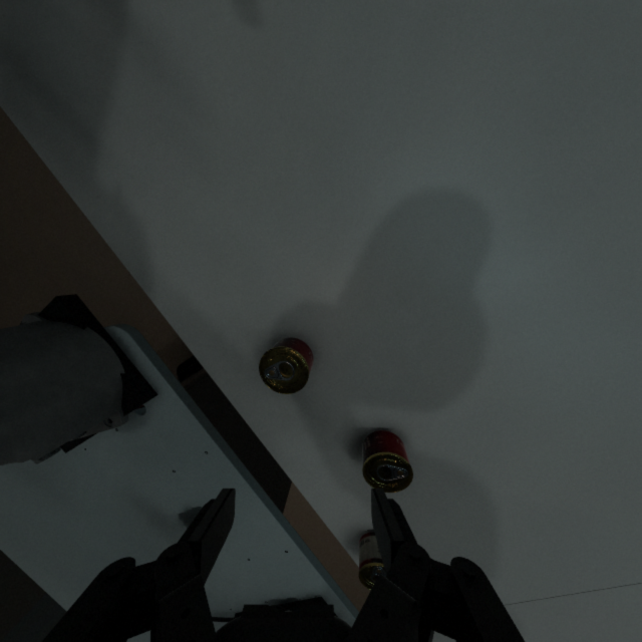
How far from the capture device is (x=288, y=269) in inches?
8.83

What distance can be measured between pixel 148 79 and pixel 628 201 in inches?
17.23

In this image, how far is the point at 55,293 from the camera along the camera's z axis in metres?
1.218

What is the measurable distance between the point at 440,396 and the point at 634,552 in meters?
0.305

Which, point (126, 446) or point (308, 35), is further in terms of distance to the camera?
point (126, 446)

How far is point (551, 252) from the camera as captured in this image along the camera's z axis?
18.7cm

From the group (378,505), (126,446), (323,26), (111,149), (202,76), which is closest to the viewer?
(378,505)

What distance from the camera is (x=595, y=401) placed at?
0.213m

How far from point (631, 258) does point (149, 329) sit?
5.252 feet

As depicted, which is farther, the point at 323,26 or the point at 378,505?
the point at 323,26

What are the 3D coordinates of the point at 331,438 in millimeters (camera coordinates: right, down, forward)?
(14, 153, 270)

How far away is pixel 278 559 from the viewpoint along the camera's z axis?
0.355 meters

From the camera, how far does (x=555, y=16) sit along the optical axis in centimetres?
15.1

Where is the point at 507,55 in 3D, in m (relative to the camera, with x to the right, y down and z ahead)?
(0.143, -0.204, 0.160)

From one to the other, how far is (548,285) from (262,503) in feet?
1.511

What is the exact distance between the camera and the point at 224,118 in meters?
0.198

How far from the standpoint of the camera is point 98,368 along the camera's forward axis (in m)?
0.257

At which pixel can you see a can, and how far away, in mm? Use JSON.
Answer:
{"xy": [386, 450], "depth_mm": 224}
